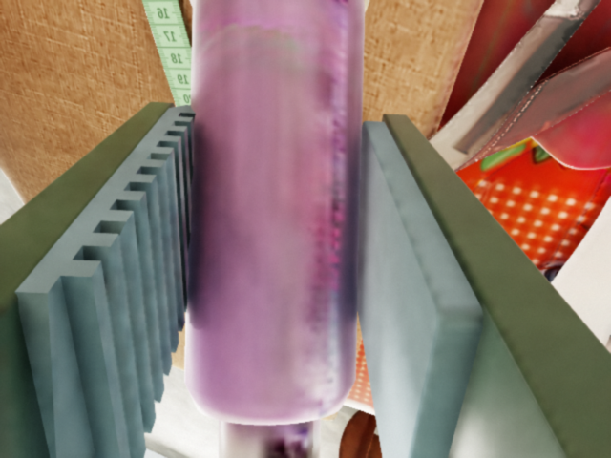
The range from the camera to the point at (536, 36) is 162 millimetres.
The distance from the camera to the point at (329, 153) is 66 millimetres.
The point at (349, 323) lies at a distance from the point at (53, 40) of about 251 millimetres.
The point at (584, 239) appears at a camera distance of 202 millimetres.
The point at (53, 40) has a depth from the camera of 256 millimetres.
